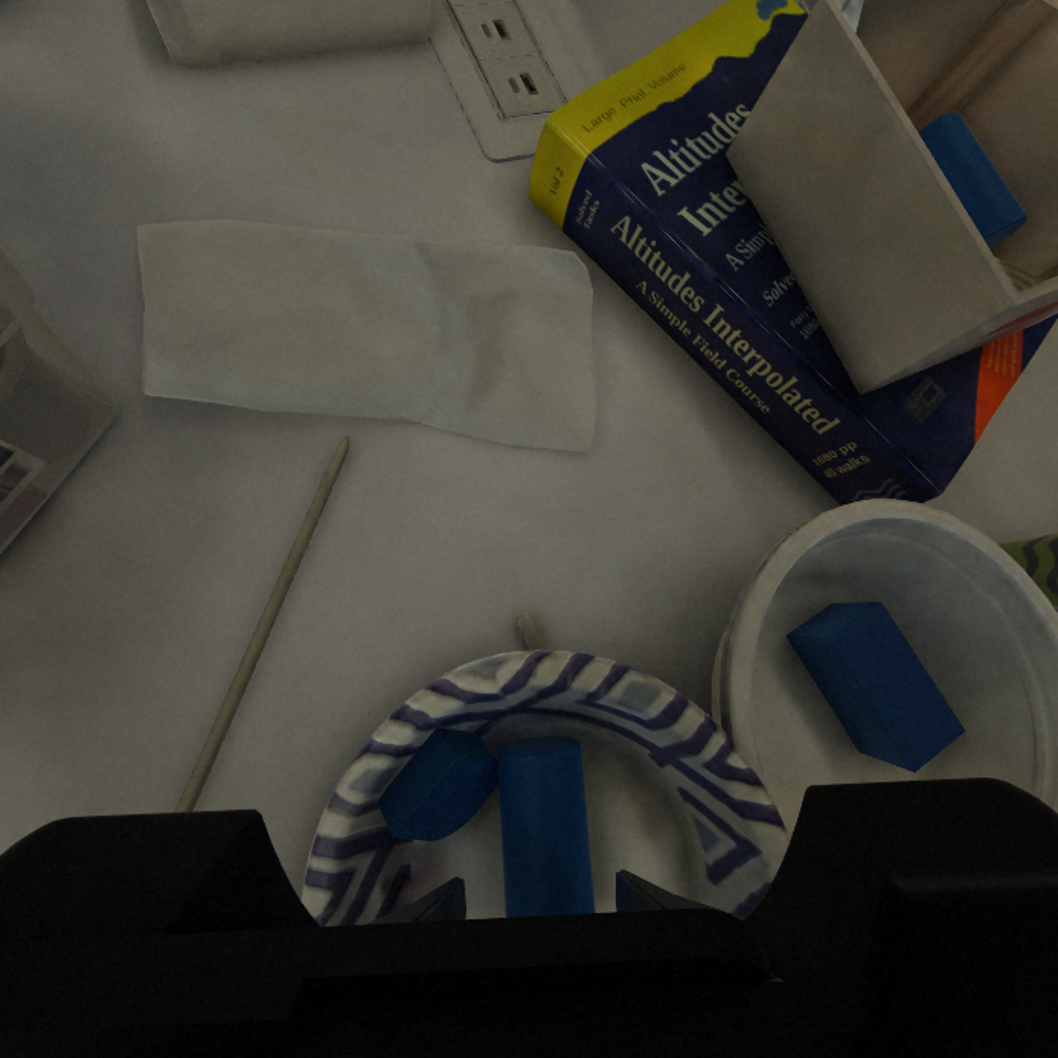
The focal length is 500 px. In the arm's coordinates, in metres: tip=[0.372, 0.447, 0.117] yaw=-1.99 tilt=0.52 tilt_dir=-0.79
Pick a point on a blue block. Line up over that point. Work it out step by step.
Blue block: pixel (549, 839)
Going straight down, the gripper lands at: (525, 856)
Gap right in the image ≈ 0.008 m
Gap up in the image ≈ 0.005 m
Image right, in the arm's axes = (cos(yaw), sin(yaw)) = (cos(-1.99), sin(-1.99)) = (-0.407, -0.913)
Image up, in the arm's axes = (-sin(yaw), cos(yaw)) = (0.913, -0.407)
Move = gap right * image right + gap up * image up = 0.008 * (-0.407, -0.913) + 0.005 * (0.913, -0.407) = (0.001, -0.009) m
Target = tip + move = (0.372, 0.447) + (0.001, -0.009) = (0.373, 0.438) m
Length of the move = sqrt(0.001^2 + (-0.009)^2) = 0.009 m
Lined up before the move (within 0.02 m)? 0.009 < 0.02, so yes
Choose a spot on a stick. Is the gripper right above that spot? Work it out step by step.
Stick: pixel (266, 621)
Going straight down, the gripper lands at: (525, 856)
Gap right in the image ≈ -0.090 m
Gap up in the image ≈ 0.076 m
Image right, in the arm's axes = (cos(yaw), sin(yaw)) = (cos(-1.99), sin(-1.99)) = (-0.407, -0.913)
Image up, in the arm's axes = (-sin(yaw), cos(yaw)) = (0.913, -0.407)
Move = gap right * image right + gap up * image up = -0.090 * (-0.407, -0.913) + 0.076 * (0.913, -0.407) = (0.106, 0.051) m
Target = tip + move = (0.372, 0.447) + (0.106, 0.051) = (0.478, 0.498) m
Length of the move = sqrt(0.106^2 + 0.051^2) = 0.118 m
Lined up (within 0.02 m)? 0.118 >= 0.02, so no
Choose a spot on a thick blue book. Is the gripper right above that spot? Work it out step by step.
Thick blue book: pixel (718, 262)
Going straight down, the gripper lands at: (525, 856)
Gap right in the image ≈ 0.093 m
Gap up in the image ≈ 0.225 m
Image right, in the arm's axes = (cos(yaw), sin(yaw)) = (cos(-1.99), sin(-1.99)) = (-0.407, -0.913)
Image up, in the arm's axes = (-sin(yaw), cos(yaw)) = (0.913, -0.407)
Move = gap right * image right + gap up * image up = 0.093 * (-0.407, -0.913) + 0.225 * (0.913, -0.407) = (0.168, -0.176) m
Target = tip + move = (0.372, 0.447) + (0.168, -0.176) = (0.540, 0.271) m
Length of the move = sqrt(0.168^2 + (-0.176)^2) = 0.243 m
Lined up (within 0.02 m)? 0.243 >= 0.02, so no
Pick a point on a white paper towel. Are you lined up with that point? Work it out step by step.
White paper towel: pixel (487, 342)
Going straight down, the gripper lands at: (525, 856)
Gap right in the image ≈ -0.005 m
Gap up in the image ≈ 0.199 m
Image right, in the arm's axes = (cos(yaw), sin(yaw)) = (cos(-1.99), sin(-1.99)) = (-0.407, -0.913)
Image up, in the arm's axes = (-sin(yaw), cos(yaw)) = (0.913, -0.407)
Move = gap right * image right + gap up * image up = -0.005 * (-0.407, -0.913) + 0.199 * (0.913, -0.407) = (0.184, -0.076) m
Target = tip + move = (0.372, 0.447) + (0.184, -0.076) = (0.556, 0.371) m
Length of the move = sqrt(0.184^2 + (-0.076)^2) = 0.199 m
Lined up (within 0.02 m)? 0.199 >= 0.02, so no
